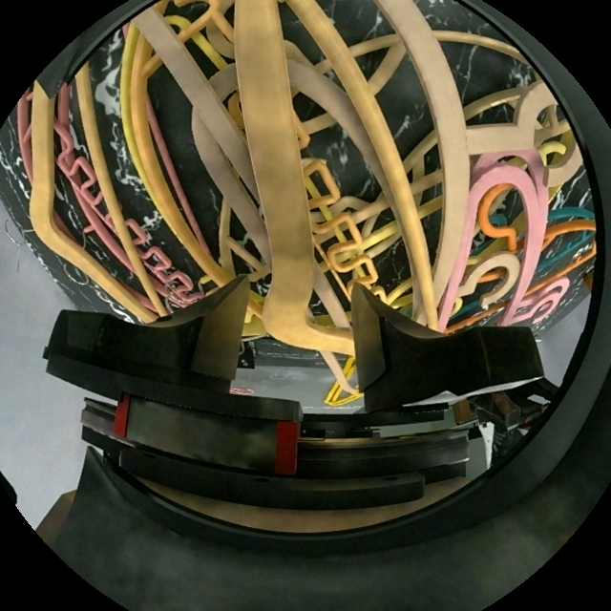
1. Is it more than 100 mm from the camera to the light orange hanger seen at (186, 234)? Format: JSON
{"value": true}
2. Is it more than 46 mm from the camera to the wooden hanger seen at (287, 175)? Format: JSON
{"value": true}
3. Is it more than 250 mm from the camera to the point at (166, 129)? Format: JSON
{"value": false}
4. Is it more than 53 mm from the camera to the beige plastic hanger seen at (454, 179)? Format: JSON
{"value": true}
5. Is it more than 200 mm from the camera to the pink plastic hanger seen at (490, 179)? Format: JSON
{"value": false}
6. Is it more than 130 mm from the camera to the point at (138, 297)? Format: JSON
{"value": true}
